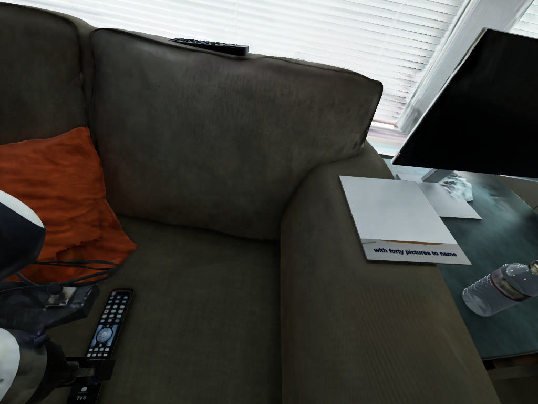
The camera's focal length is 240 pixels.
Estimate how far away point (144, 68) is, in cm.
54.4
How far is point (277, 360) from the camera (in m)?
0.53
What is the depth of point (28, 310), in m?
0.29
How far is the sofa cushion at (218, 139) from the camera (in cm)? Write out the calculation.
True size ≈ 64.3 cm
Endpoints: (93, 118), (340, 161)
Apparent size = √((340 - 93)² + (161 - 118)²) = 251 px
Distance = focal length · true size / apparent size = 240 · 64.3 / 251 = 61.5 cm
